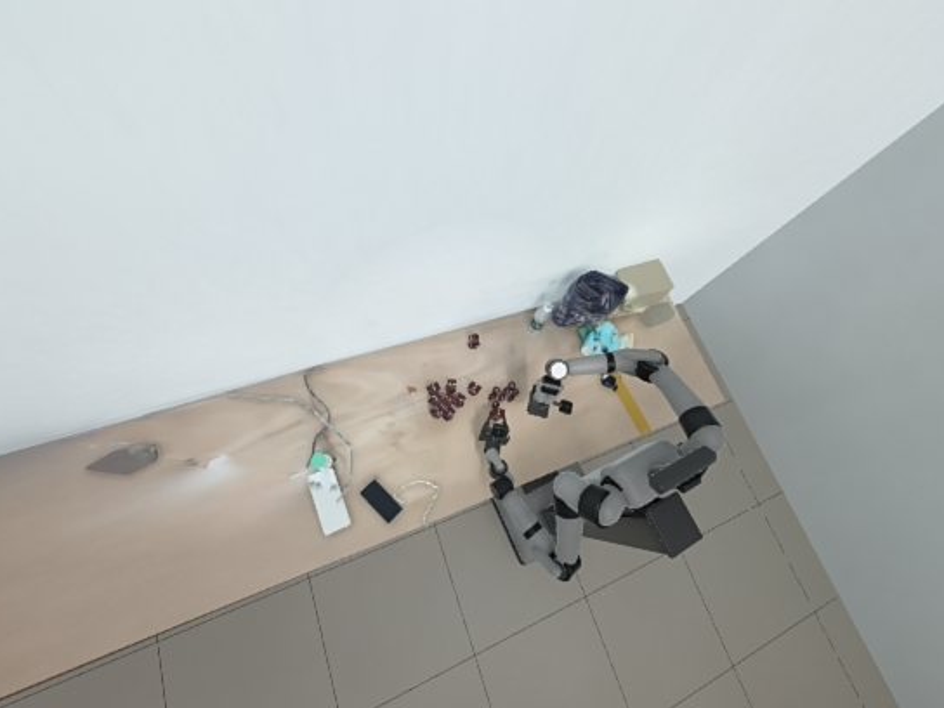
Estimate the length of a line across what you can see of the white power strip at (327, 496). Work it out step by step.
True span ~ 19.7 cm
Endpoints: (319, 472), (338, 530)
Span in pixels = sqrt((338 - 319)**2 + (530 - 472)**2) = 61 px
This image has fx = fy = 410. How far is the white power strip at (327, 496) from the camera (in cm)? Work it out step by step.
Distance from the camera = focal length * true span / span in pixels = 410 * 19.7 / 61 = 132.4 cm
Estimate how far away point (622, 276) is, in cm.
164.7
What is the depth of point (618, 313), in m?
1.773
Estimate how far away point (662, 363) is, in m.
1.195
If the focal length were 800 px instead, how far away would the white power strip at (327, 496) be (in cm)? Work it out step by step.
Distance from the camera = focal length * true span / span in pixels = 800 * 19.7 / 61 = 258.4 cm
